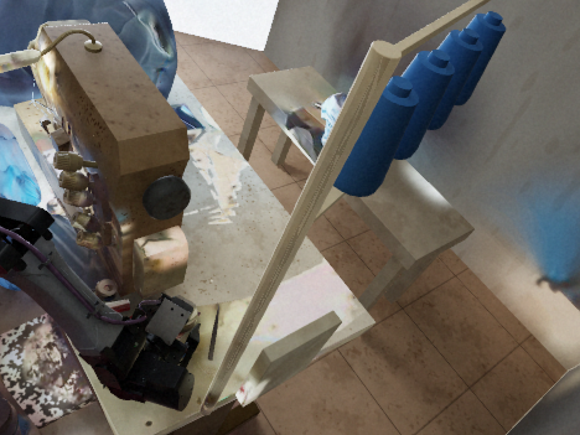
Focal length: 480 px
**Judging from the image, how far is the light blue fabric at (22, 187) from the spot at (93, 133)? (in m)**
0.375m

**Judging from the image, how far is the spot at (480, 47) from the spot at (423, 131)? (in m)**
0.123m

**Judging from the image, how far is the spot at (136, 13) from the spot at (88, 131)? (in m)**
0.464m

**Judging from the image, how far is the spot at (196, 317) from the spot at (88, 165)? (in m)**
0.348m

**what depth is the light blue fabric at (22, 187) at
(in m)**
0.982m

